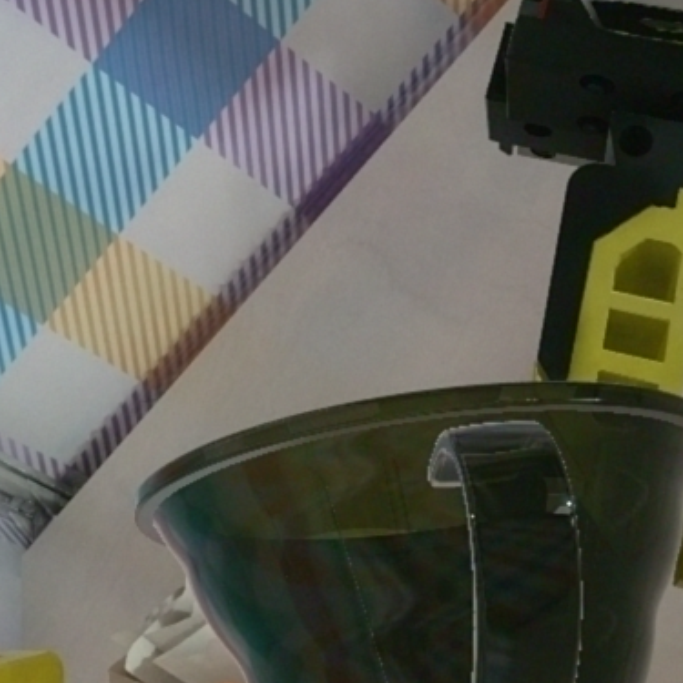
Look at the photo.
What depth would a depth sensor at the camera report for the dark green dripper @ 443,556, in metres?
0.181 meters

How far back from the lens is the spot at pixel 326,263, in metres?
0.754 meters

I'd like to know the distance between the spot at pixel 312,381 and the dark green dripper @ 443,556. (Unit: metres)
0.514 meters

Checking: how far is the spot at pixel 223,119 from my camera right now, in metres?
0.819 meters

checking depth order, the spot at pixel 578,248 or the spot at pixel 13,421 nearer the camera?
the spot at pixel 578,248

